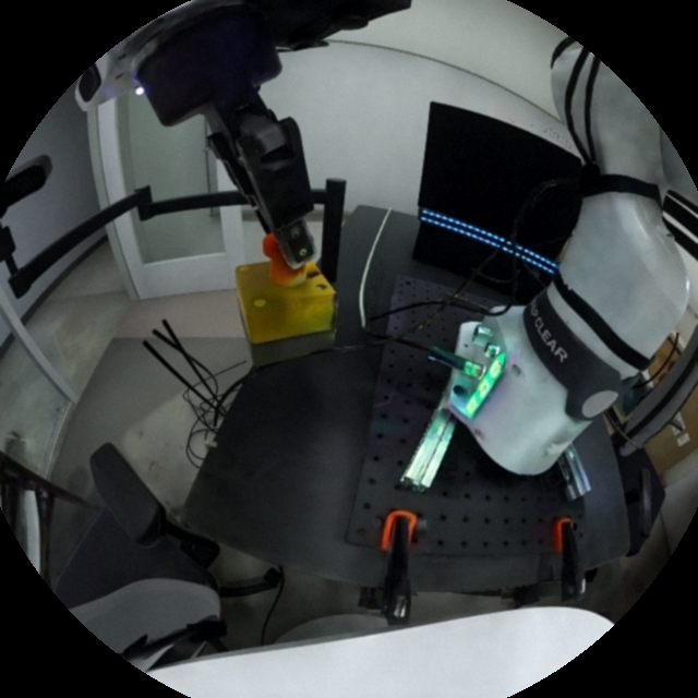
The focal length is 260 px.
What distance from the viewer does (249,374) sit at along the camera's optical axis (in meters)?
0.211

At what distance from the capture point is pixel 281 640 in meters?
0.475

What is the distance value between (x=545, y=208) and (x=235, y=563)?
1365 mm

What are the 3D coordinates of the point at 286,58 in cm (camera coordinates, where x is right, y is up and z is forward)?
(-37.8, 175.0, 85.3)

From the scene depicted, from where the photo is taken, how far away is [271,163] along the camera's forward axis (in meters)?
0.092

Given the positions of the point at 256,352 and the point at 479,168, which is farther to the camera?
the point at 479,168

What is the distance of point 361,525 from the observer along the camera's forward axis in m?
0.199

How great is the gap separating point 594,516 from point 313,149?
1.995 metres

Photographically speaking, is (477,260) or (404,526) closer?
(404,526)

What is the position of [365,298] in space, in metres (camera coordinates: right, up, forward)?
(0.029, 0.088, 0.452)

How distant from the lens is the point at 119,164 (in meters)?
0.878

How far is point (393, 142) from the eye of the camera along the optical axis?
135.1cm

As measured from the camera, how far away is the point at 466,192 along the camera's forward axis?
0.447 metres

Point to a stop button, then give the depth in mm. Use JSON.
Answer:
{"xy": [289, 329], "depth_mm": 193}

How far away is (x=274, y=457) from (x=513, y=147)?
2.004 ft

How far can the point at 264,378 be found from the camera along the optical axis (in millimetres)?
312

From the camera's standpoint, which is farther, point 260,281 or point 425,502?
point 425,502

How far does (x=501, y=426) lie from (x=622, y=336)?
0.442ft
